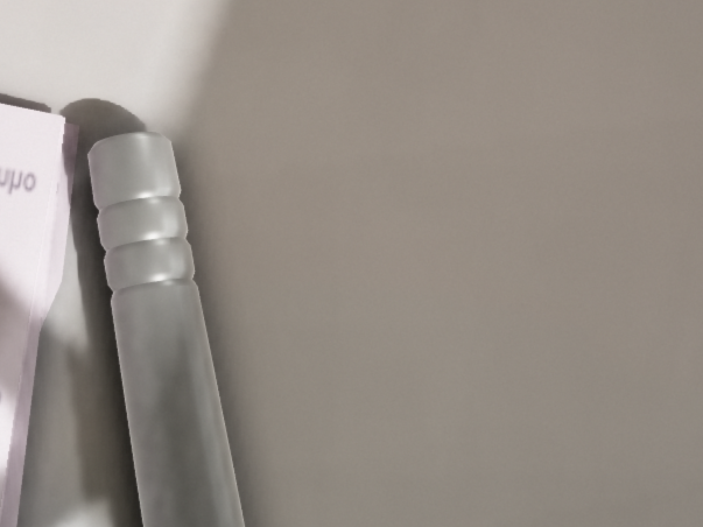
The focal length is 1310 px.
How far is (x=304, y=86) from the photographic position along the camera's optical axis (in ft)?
0.56

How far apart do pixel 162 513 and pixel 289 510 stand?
0.02 meters

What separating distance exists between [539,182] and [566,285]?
0.01 m

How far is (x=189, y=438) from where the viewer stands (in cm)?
15.1

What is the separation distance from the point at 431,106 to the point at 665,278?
39 mm

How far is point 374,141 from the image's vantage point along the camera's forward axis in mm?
172

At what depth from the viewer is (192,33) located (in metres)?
0.17

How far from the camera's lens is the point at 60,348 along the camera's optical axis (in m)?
0.16

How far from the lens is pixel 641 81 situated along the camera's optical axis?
18.1cm

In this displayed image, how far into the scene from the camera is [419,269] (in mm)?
171

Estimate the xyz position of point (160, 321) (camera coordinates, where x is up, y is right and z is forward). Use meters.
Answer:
(-0.007, -0.022, 0.153)

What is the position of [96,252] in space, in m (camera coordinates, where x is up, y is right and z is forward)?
(0.001, -0.032, 0.163)

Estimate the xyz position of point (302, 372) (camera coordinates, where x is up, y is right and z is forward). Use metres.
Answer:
(-0.014, -0.006, 0.167)

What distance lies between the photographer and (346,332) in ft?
0.55

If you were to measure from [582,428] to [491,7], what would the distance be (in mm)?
57

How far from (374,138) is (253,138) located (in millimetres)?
16

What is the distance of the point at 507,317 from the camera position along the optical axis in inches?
6.82

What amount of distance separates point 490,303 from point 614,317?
17 mm
